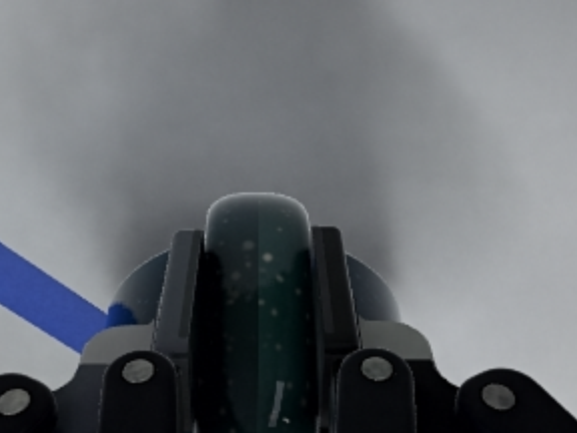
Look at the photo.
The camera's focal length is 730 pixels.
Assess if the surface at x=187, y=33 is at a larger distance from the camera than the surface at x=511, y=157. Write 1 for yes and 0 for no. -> 0
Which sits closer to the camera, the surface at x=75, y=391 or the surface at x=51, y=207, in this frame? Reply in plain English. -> The surface at x=75, y=391 is closer.
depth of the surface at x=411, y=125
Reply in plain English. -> Approximately 213 mm.
